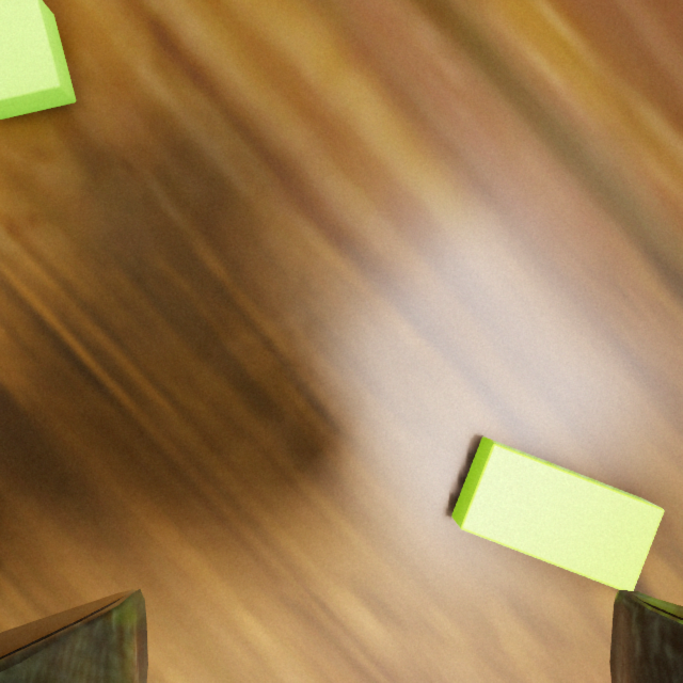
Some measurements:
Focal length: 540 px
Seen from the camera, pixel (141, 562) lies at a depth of sixteen centimetres.
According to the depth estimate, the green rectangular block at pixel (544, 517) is sixteen centimetres from the camera.
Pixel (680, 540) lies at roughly seventeen centimetres from the camera.
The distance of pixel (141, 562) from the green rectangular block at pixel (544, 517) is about twelve centimetres.
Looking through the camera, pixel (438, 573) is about seventeen centimetres away.
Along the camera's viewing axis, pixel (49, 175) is sixteen centimetres out.
